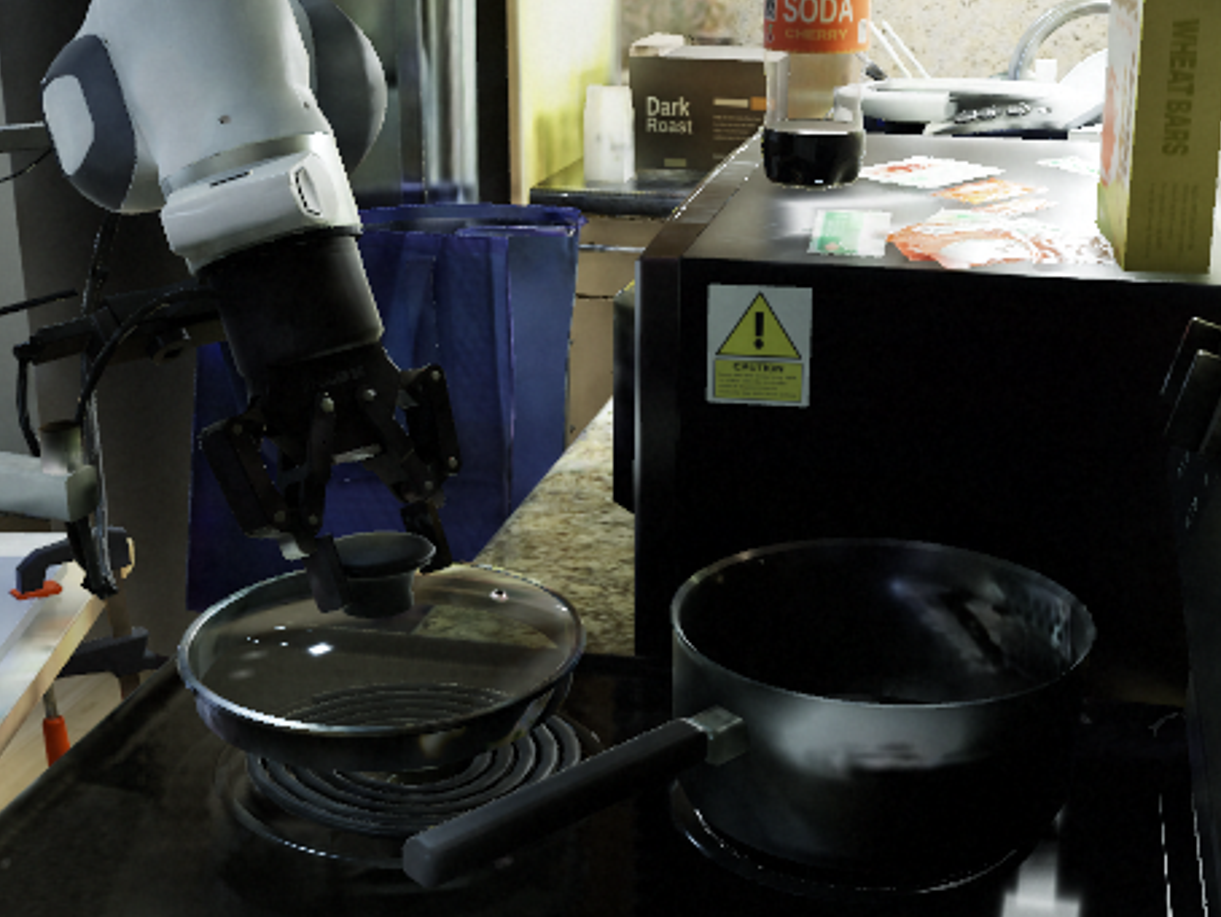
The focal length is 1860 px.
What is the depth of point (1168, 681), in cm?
109.2
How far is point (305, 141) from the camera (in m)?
0.895
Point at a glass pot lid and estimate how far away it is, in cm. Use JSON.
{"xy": [509, 673], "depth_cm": 90.7}
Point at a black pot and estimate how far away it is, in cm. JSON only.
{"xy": [953, 732], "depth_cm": 81.8}
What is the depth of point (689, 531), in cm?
111.5
